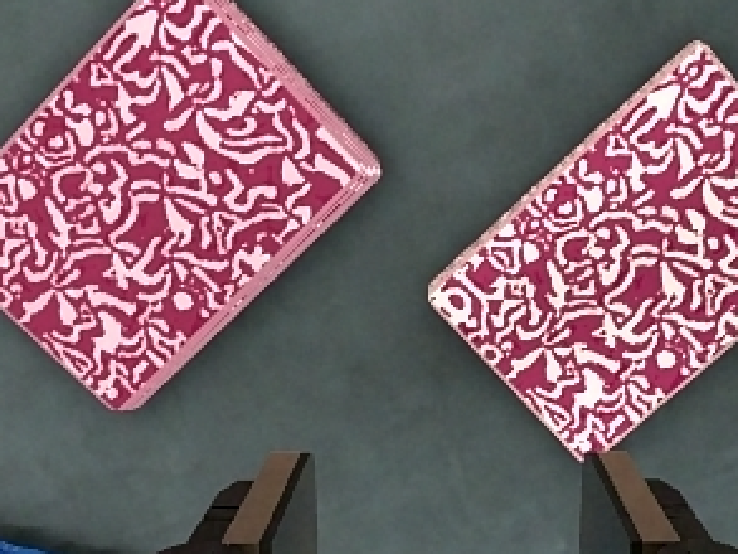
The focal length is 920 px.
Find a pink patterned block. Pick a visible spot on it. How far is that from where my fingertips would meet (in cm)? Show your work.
Where the fingertips would meet: pixel (448, 515), depth ~ 15.3 cm
Pink patterned block: pixel (610, 275), depth ~ 23.0 cm
Forward = object depth - fingertip depth = 23.0 - 15.3 = 7.7 cm
Right of the fingertips ~ 4.1 cm
Down from the fingertips ~ -4.7 cm
Total distance = sqrt(forward**2 + right**2 + down**2) = sqrt(7.7**2 + 4.1**2 + (-4.7)**2) = 9.9 cm
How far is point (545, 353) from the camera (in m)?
0.23
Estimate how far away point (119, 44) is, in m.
0.21
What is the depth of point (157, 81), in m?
0.21
